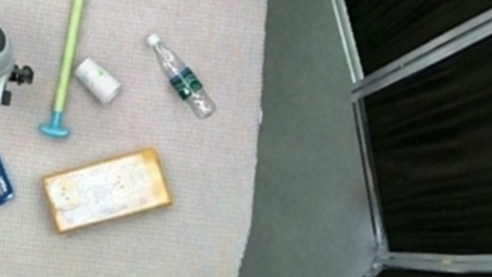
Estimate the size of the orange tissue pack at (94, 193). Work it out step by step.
Real size ≈ 27.3 cm
Edge pixels: (49, 206), (164, 174)
Apparent size = √((164 - 49)² + (206 - 174)²) = 119 px
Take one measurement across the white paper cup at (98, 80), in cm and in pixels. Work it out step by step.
Real size ≈ 11.5 cm
Edge pixels: (81, 63), (114, 96)
Apparent size = √((114 - 81)² + (96 - 63)²) = 47 px
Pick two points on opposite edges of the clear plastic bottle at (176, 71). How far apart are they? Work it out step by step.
Real size ≈ 21.5 cm
Edge pixels: (155, 43), (209, 115)
Apparent size = √((209 - 155)² + (115 - 43)²) = 90 px
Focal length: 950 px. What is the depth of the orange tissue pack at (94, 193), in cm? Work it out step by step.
Distance from the camera = focal length · real size / apparent size = 950 · 27.3 / 119 = 217.9 cm
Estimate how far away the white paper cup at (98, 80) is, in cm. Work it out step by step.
Distance from the camera = focal length · real size / apparent size = 950 · 11.5 / 47 = 232.4 cm
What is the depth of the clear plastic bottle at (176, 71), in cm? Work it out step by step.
Distance from the camera = focal length · real size / apparent size = 950 · 21.5 / 90 = 226.9 cm
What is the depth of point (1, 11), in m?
2.244
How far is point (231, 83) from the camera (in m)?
2.301
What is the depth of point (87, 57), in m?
2.261
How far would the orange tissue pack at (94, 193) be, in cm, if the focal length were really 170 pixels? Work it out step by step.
Distance from the camera = focal length · real size / apparent size = 170 · 27.3 / 119 = 39.0 cm
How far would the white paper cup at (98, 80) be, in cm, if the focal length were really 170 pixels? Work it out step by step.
Distance from the camera = focal length · real size / apparent size = 170 · 11.5 / 47 = 41.6 cm
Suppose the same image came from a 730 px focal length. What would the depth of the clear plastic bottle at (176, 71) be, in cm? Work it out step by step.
Distance from the camera = focal length · real size / apparent size = 730 · 21.5 / 90 = 174.4 cm
